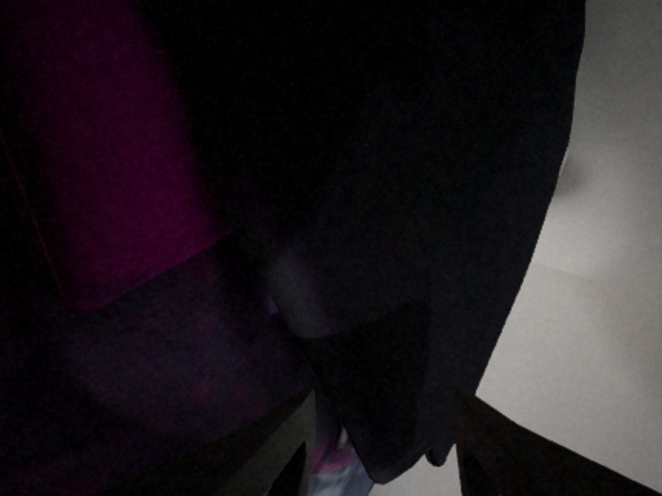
Input: If I drew a straight line from the point at [476, 29] to the point at [441, 413], how long would it be? (in inches) Tell me briefly.
Output: About 5.5 in.
Input: Looking at this photo, what's the depth of the point at [166, 314]? (in inches) Answer in a sentence.
Output: It's roughly 3.8 in from the lens.
Input: How far are the point at [347, 9] and the point at [645, 221] from each other? (in inches) Answer in a sentence.
Output: I get 13.4 in.
Input: What distance separates the point at [645, 221] from the camera? (in inches) Tell me briefly.
Output: 12.3 in.
Input: how far is the point at [403, 186] from the point at [166, 314] in real life
(in inches) Answer in a sentence.
Output: That's roughly 2.3 in.
Input: Can you tell me which is farther away, the point at [484, 269] or the point at [403, 186]? Answer in a sentence.
Output: It would be the point at [484, 269].
Input: The point at [476, 29] — depth? (in inches) Tell me briefly.
Output: About 4.2 in.
Input: Who's farther from the camera here, the point at [441, 413] or the point at [347, 9]? Answer in a sentence.
Output: I'd go with the point at [441, 413].
